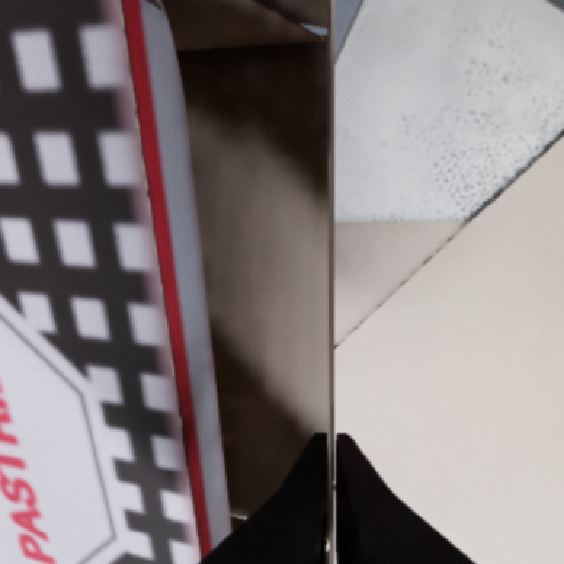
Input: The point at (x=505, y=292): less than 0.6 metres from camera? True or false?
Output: True
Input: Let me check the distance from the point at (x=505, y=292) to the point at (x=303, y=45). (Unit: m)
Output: 0.192
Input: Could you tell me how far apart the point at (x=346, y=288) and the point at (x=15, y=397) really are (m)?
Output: 0.195
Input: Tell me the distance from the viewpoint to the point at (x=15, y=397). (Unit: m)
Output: 0.098
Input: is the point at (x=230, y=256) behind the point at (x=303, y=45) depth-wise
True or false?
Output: True
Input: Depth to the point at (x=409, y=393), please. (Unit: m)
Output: 0.285
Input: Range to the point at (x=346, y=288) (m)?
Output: 0.268
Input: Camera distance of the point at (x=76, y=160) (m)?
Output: 0.075
